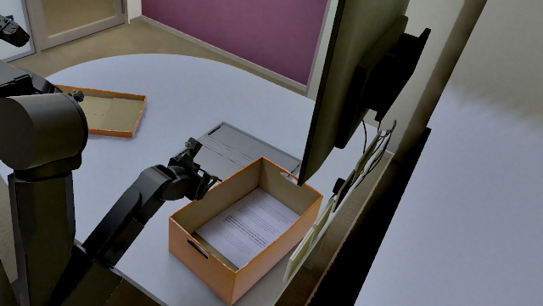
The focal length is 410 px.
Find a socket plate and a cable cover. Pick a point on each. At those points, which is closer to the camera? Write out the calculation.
Socket plate: pixel (321, 223), depth ≈ 105.2 cm
Cable cover: pixel (250, 146), depth ≈ 160.1 cm
Depths: 105.2 < 160.1
Closer: socket plate
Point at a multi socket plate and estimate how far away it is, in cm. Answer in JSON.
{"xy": [360, 166], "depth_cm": 125.2}
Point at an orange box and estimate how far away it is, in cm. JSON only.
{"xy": [216, 199], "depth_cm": 123.3}
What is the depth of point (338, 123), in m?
1.08
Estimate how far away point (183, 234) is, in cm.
105.7
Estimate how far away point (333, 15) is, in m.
2.66
